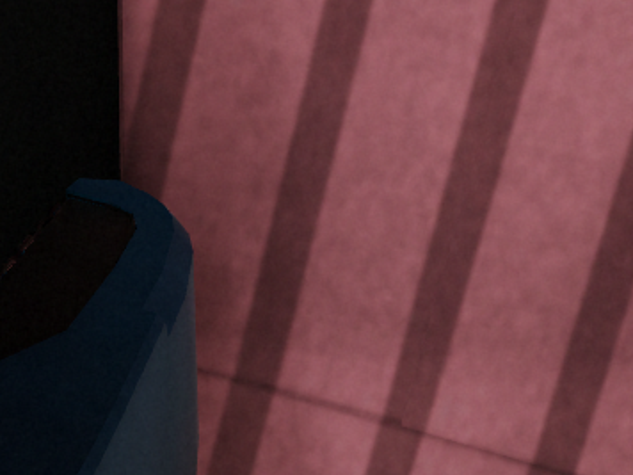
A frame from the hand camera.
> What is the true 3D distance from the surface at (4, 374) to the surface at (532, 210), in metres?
about 0.110m
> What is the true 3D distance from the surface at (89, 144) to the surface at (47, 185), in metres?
about 0.010m
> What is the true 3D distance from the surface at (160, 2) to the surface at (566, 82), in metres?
about 0.066m
